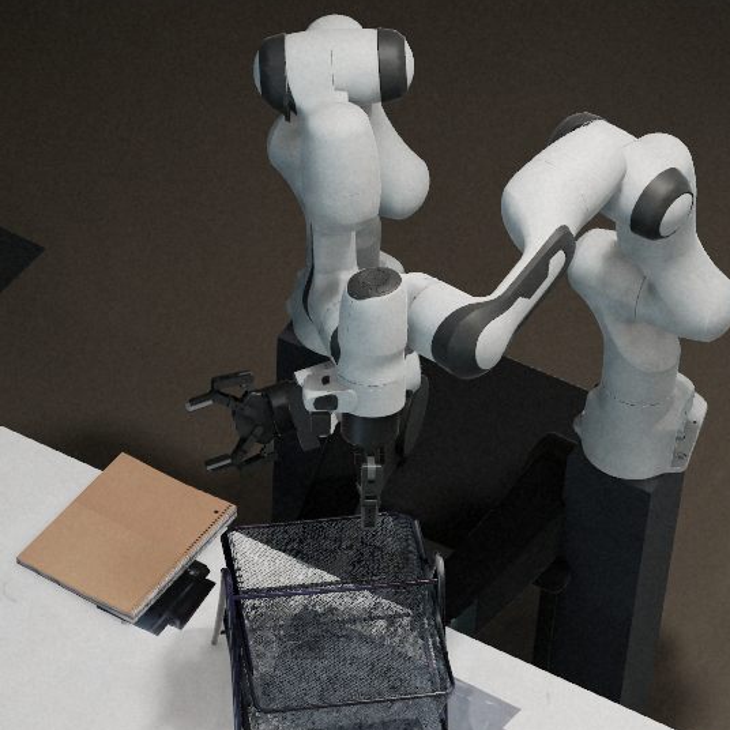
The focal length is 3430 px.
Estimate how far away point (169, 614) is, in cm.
477.6
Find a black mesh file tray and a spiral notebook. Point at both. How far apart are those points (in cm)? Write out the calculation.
Black mesh file tray: pixel (233, 612), depth ≈ 447.7 cm
Spiral notebook: pixel (105, 545), depth ≈ 484.2 cm
Gap across the image ≈ 22.7 cm
Depth gap = 484.2 - 447.7 = 36.5 cm
Distance = √(gap across the image² + depth gap²) = √(22.7² + 36.5²) = 43.0 cm
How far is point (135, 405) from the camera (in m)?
6.083
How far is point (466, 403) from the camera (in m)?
5.513
